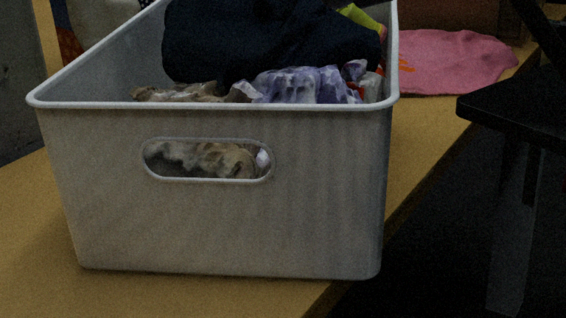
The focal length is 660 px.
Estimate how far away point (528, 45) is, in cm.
110.5
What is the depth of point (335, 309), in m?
1.668
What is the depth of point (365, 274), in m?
0.543
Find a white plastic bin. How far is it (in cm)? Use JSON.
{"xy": [113, 196], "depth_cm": 53.9}
